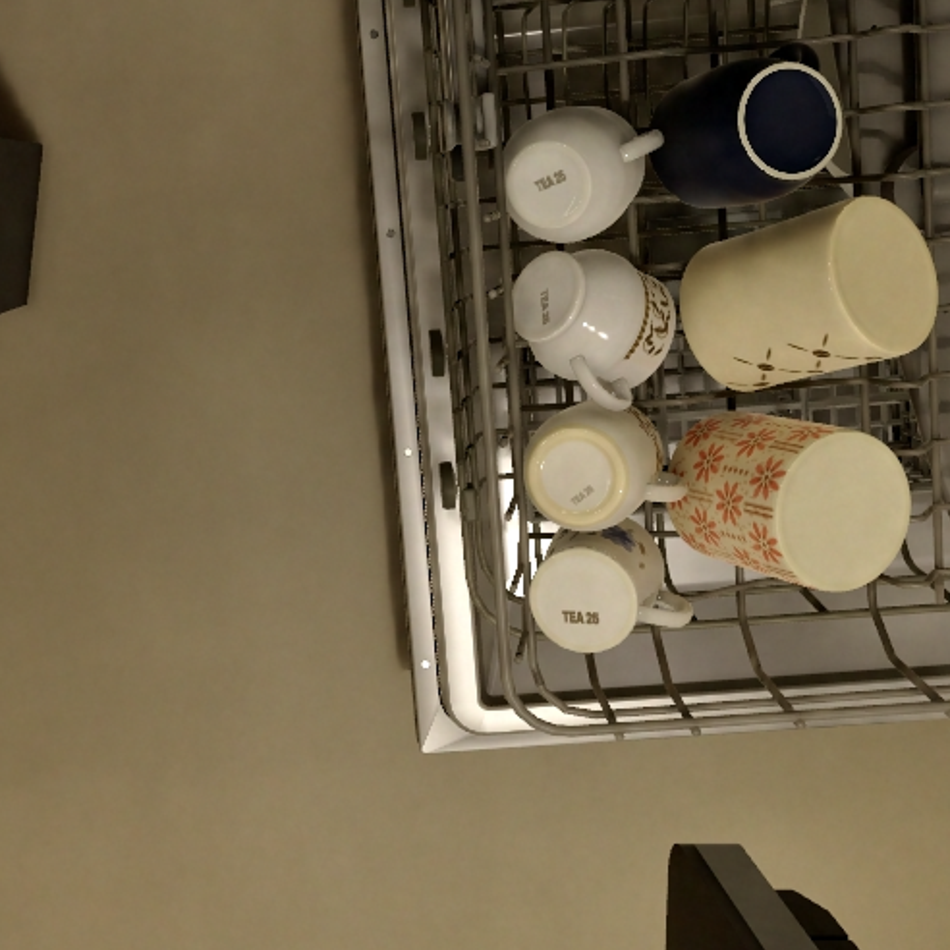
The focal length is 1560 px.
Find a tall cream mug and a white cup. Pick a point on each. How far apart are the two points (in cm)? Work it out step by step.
Tall cream mug: at (796, 271), depth ≈ 73.7 cm
White cup: at (611, 458), depth ≈ 76.4 cm
Difference in the image plane ≈ 12.1 cm
Depth difference = 76.4 - 73.7 = 2.7 cm
Distance = √(difference in the image plane² + depth difference²) = √(12.1² + 2.7²) = 12.4 cm
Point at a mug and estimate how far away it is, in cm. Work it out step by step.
Pixel: (757, 481)
Opposite edges: (668, 467), (907, 527)
Apparent size = √((907 - 668)² + (527 - 467)²) = 246 px
True size ≈ 12.0 cm
Distance from the camera = focal length · true size / apparent size = 1560 · 12.0 / 246 = 76.1 cm
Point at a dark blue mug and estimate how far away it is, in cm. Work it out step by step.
Pixel: (784, 118)
Opposite edges: (650, 164), (837, 102)
Apparent size = √((837 - 650)² + (164 - 102)²) = 197 px
True size ≈ 9.6 cm
Distance from the camera = focal length · true size / apparent size = 1560 · 9.6 / 197 = 76.0 cm
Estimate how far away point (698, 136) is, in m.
0.756
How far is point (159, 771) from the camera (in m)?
1.410
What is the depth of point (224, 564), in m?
1.384
